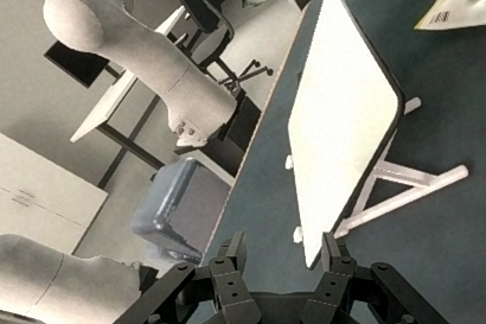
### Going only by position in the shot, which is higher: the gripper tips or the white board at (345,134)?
the white board at (345,134)

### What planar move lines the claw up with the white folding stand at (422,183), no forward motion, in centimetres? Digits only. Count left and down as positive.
[-15.0, -0.5]

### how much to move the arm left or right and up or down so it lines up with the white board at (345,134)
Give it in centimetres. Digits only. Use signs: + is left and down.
[-5.7, -6.1]

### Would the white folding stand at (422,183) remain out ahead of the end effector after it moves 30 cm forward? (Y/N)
N

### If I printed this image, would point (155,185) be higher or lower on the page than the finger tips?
higher

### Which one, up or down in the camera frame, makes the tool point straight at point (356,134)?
up

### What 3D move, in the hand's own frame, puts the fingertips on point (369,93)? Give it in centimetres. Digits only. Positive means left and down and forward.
[-6.9, -9.8, 8.1]

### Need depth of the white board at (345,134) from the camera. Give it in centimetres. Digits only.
29.7

